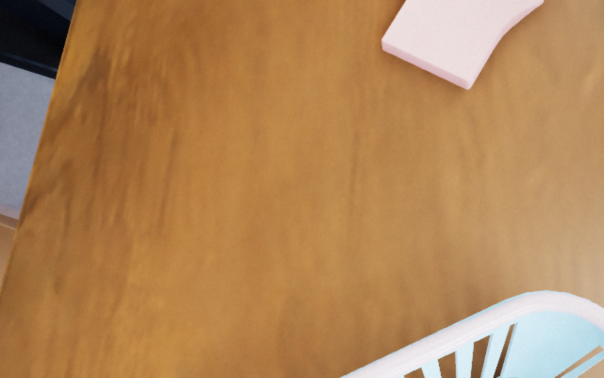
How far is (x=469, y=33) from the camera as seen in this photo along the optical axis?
29.6 centimetres

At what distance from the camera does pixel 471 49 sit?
0.963 feet

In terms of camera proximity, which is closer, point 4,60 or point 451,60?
point 451,60

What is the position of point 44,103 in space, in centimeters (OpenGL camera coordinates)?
(-27.3, 9.1, -76.5)

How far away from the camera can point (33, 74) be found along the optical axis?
0.773 metres

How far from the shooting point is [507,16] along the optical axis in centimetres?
29.5

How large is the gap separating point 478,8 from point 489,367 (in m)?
0.148

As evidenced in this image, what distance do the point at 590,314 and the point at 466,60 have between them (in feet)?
0.455

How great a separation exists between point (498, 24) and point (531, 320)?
141 millimetres

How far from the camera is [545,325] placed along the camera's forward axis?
0.204 meters

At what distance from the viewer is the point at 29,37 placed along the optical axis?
0.998 metres

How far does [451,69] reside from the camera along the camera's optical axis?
0.961 feet

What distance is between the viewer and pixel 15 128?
770mm

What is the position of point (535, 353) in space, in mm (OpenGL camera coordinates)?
(73, -52, -227)

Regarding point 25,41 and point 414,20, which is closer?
point 414,20

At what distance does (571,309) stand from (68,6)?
74.6 cm

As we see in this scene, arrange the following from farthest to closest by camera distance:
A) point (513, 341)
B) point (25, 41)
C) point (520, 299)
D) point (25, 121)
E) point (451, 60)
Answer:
1. point (25, 41)
2. point (25, 121)
3. point (451, 60)
4. point (513, 341)
5. point (520, 299)
